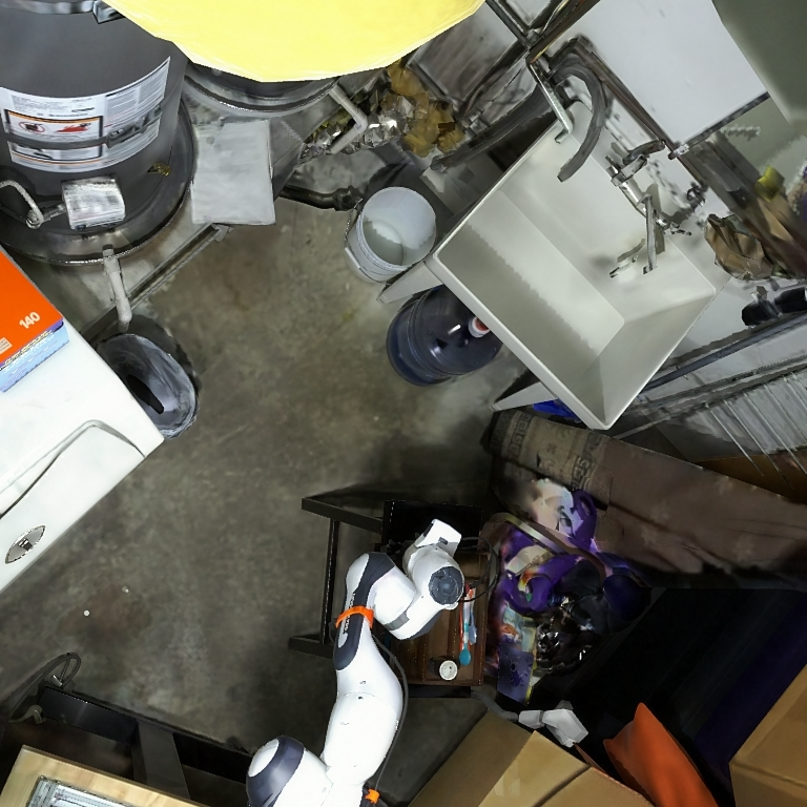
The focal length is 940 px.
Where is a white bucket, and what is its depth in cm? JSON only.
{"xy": [396, 245], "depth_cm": 302.4}
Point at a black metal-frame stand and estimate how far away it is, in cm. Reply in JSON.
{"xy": [405, 521], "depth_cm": 222.5}
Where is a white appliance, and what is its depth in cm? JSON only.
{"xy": [21, 545], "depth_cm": 180.6}
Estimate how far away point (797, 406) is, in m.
2.592
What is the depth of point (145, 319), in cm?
276.5
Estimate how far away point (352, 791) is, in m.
1.476
